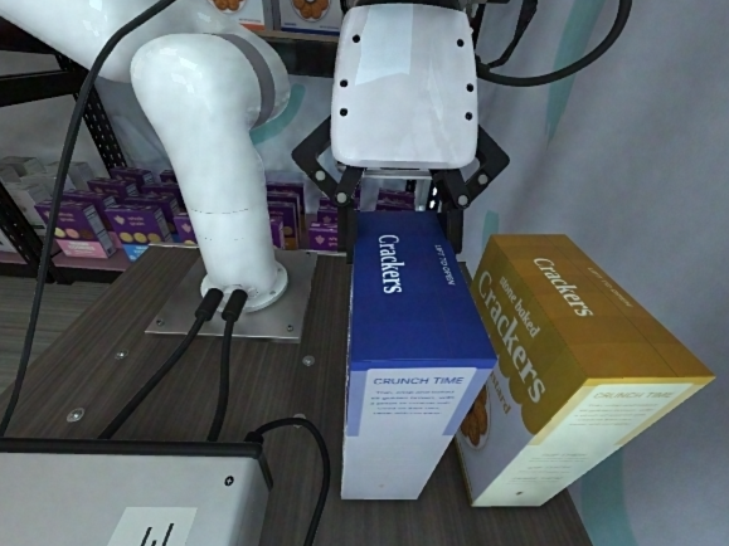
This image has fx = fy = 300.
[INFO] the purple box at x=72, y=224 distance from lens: 36.0 inches
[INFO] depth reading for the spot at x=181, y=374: 14.3 inches
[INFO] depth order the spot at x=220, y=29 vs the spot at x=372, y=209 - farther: the spot at x=372, y=209
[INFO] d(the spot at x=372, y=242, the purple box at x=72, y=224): 45.3 inches
